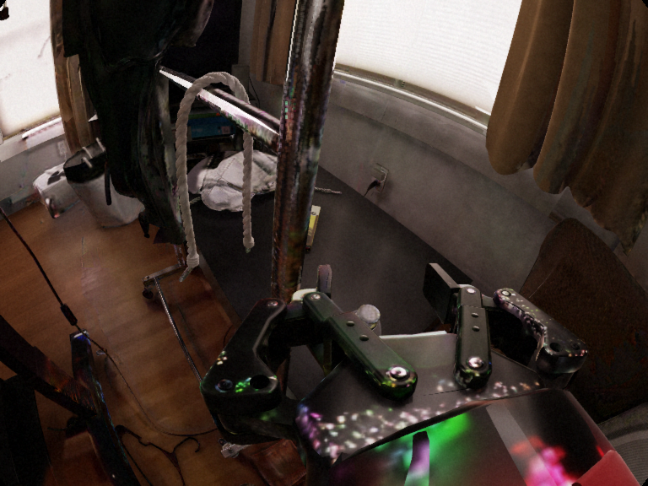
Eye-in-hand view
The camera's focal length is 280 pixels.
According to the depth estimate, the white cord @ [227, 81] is 9.2 inches from the camera.
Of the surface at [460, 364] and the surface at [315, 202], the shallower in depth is the surface at [460, 364].
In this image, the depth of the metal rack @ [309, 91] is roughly 4.8 inches.
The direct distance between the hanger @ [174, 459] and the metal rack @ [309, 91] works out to 37.8 inches.
